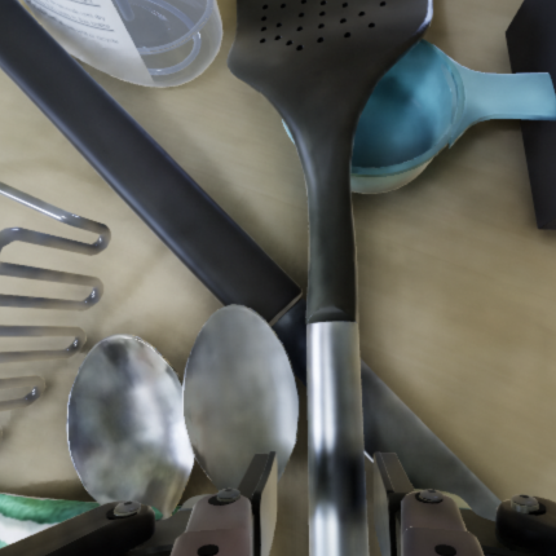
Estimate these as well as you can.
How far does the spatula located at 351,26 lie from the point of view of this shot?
17.1 cm
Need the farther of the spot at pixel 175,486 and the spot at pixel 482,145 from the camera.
The spot at pixel 482,145
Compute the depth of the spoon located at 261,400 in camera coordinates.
16.4 cm
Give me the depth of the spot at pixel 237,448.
15.9 cm
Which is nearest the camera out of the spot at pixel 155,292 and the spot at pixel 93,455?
The spot at pixel 93,455
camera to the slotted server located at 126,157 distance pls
17.6 cm
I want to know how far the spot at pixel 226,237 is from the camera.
16.8 cm
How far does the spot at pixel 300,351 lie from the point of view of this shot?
16.4 cm
